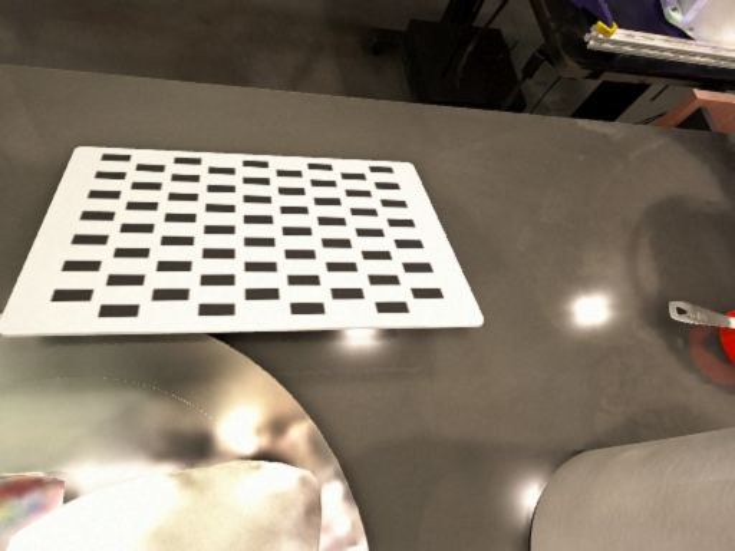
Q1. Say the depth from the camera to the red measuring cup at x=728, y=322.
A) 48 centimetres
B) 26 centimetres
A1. A

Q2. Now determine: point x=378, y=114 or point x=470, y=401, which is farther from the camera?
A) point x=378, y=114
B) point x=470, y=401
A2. A

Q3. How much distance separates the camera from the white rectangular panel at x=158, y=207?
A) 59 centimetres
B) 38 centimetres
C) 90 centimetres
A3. B

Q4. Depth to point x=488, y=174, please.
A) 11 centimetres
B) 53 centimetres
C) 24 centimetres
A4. B

